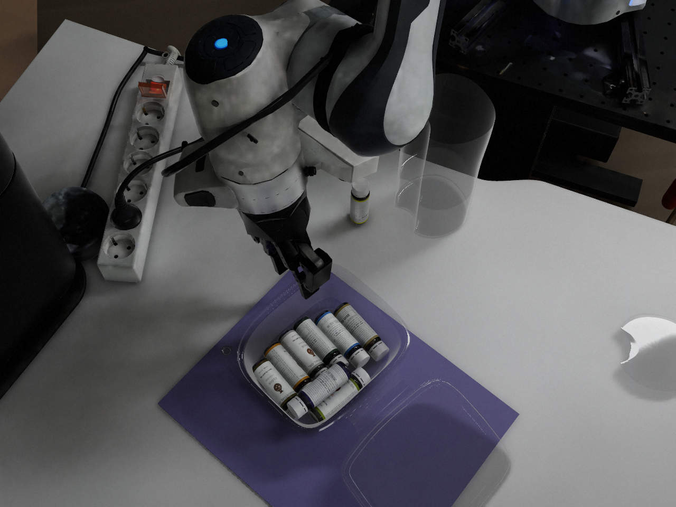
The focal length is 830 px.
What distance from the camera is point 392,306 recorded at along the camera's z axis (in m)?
1.03

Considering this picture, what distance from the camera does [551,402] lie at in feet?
3.18

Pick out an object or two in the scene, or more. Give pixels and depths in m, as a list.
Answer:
- white bottle (340, 335): 0.977 m
- black power cable (113, 103): 1.167 m
- clear container (447, 146): 0.898 m

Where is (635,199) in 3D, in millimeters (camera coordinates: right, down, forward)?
(689, -124, 1935)

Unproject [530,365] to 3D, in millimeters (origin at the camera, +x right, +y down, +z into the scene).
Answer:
(229, 133, 991)

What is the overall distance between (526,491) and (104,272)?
55.9 cm

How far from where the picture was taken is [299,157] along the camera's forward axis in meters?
0.79

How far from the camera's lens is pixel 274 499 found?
0.91 metres

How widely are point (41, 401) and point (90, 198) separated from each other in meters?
0.26

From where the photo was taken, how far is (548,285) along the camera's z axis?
1042mm

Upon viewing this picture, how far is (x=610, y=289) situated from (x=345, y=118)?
19.67 inches

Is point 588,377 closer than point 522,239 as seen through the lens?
Yes

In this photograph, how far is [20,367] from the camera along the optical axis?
98.3 centimetres

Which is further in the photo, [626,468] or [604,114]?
[604,114]

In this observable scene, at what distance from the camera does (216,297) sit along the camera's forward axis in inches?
40.67

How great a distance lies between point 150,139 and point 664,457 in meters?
0.75

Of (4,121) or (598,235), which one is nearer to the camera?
(598,235)

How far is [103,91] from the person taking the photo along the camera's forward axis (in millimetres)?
1188
